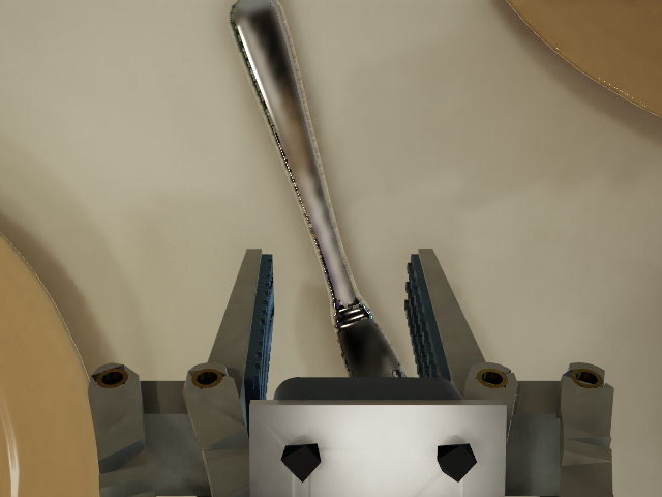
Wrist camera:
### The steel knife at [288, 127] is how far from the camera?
~236 mm

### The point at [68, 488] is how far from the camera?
~217 mm

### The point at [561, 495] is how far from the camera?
~114 mm

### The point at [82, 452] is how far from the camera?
~216 mm

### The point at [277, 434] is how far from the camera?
~74 mm

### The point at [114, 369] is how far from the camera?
~139 mm

